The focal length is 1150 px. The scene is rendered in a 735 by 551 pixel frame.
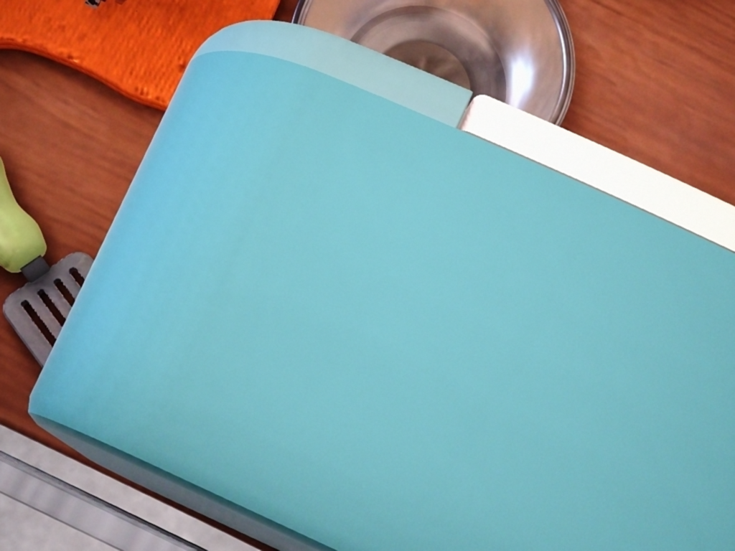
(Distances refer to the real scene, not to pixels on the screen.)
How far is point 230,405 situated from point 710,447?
98mm

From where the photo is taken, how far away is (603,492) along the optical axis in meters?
0.229

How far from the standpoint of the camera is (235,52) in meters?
0.251

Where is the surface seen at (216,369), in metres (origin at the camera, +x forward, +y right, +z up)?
(0.227, -0.030, -0.019)

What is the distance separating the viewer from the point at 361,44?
40.9cm

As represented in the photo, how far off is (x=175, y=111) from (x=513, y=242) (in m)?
0.081

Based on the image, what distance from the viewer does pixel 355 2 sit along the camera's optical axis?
404 mm

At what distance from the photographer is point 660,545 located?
0.228 metres

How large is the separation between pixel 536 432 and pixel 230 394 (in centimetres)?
6.2

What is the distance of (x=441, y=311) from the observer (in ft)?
0.770

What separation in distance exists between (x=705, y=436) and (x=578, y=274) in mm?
42

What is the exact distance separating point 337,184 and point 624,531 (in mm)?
91

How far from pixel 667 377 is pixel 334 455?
0.071 metres

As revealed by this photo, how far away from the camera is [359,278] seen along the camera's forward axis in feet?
0.770

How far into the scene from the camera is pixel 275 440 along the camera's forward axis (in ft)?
0.738

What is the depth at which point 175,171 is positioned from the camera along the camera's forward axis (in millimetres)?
244

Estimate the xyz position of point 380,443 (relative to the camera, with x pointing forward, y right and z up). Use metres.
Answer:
(0.227, 0.002, -0.033)

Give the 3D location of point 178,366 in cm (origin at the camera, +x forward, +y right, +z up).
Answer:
(22.6, -3.7, -1.8)
